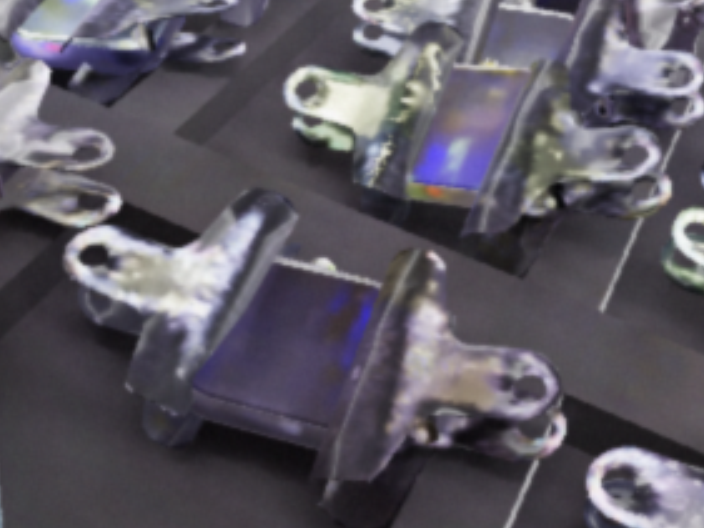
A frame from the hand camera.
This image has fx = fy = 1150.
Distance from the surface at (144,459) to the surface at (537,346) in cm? ~8.7 cm.
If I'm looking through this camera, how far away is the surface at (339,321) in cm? ~23.2 cm.
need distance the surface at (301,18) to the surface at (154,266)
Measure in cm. ~13.1 cm.
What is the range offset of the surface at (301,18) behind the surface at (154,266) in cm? ~10.5 cm.
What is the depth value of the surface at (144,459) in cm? ~22.8 cm.
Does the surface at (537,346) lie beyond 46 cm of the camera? No.
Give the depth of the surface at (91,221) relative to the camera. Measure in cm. ~24.6 cm.
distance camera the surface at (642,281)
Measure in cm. ~29.5 cm.
